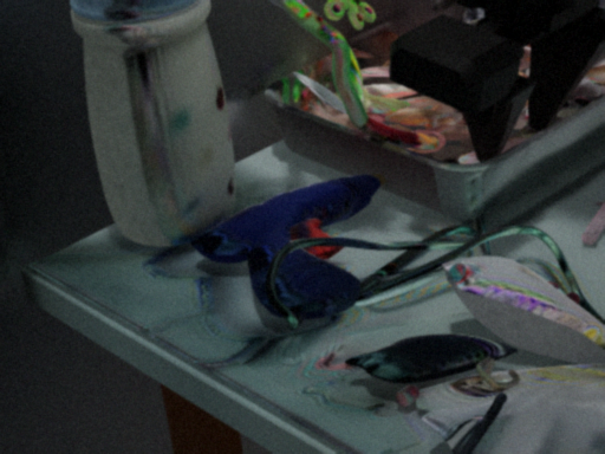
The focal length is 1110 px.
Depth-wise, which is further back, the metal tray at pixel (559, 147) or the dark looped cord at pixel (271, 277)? The metal tray
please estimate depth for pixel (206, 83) Approximately 62.7 centimeters
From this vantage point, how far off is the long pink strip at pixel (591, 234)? Approximately 62.7 centimeters
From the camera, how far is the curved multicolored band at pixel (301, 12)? Approximately 62.0 centimeters
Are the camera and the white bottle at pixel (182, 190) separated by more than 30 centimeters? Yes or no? Yes
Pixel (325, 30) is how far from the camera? Approximately 61.6 centimeters
